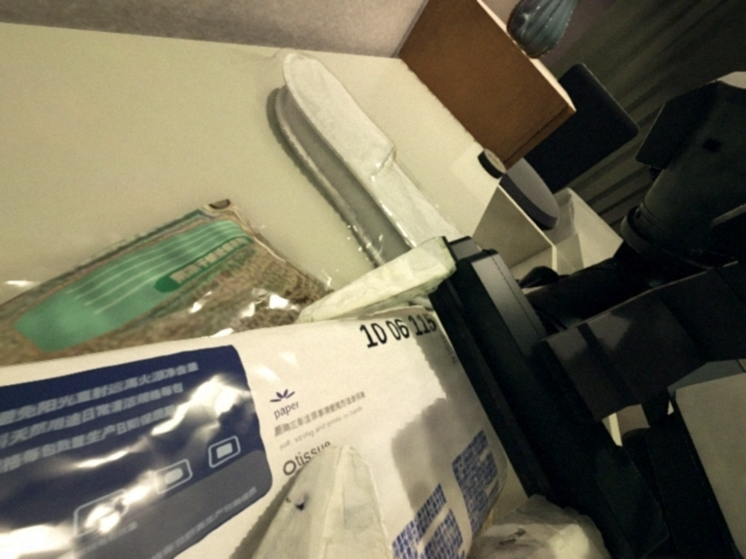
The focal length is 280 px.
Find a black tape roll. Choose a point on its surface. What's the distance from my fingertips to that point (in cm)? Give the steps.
Where the fingertips would meet: at (341, 470), depth ≈ 7.2 cm
Black tape roll: at (491, 165), depth ≈ 51.6 cm
Ahead = object depth - fingertip depth = 51.6 - 7.2 = 44.4 cm
Right of the fingertips ≈ 22.8 cm
Down from the fingertips ≈ -26.0 cm
Total distance = √(ahead² + right² + down²) = √(44.4² + 22.8² + (-26.0)²) = 56.3 cm
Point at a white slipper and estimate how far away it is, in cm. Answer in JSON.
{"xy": [356, 151], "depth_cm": 22.3}
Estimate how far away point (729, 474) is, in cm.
30.7
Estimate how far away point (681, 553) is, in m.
0.342
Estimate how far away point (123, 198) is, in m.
0.151
